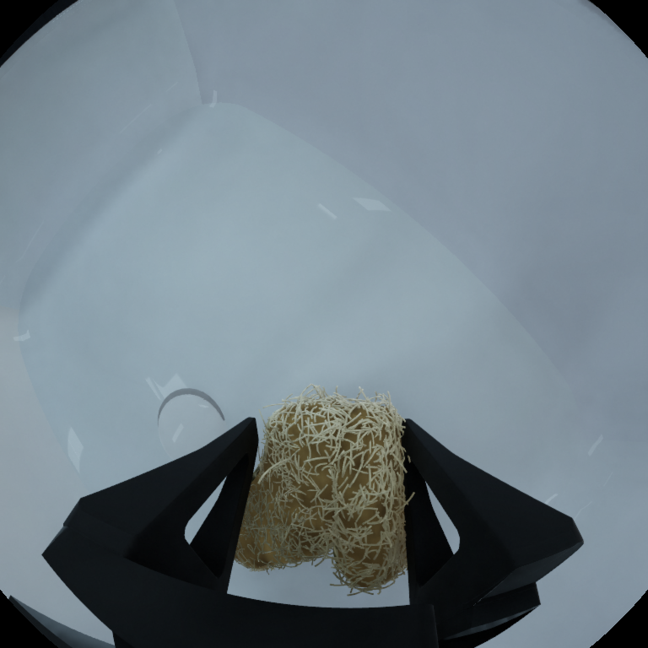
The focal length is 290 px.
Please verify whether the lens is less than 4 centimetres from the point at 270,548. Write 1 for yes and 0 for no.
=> 0
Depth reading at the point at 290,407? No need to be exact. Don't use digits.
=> Ten centimetres
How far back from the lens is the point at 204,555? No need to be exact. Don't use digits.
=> Seven centimetres
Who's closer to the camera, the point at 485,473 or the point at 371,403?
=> The point at 485,473
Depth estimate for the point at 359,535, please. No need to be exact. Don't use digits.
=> Seven centimetres
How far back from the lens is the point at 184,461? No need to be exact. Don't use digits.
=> Six centimetres
